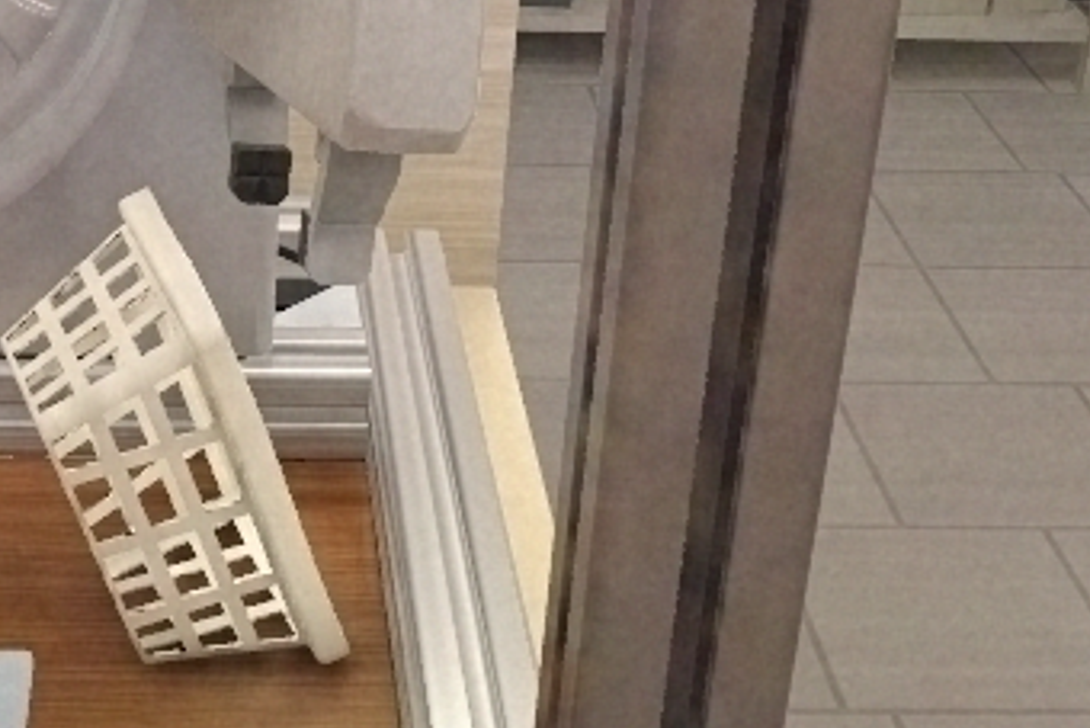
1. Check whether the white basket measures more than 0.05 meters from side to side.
yes
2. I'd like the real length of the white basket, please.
around 0.140 meters
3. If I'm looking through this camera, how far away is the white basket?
around 0.656 meters
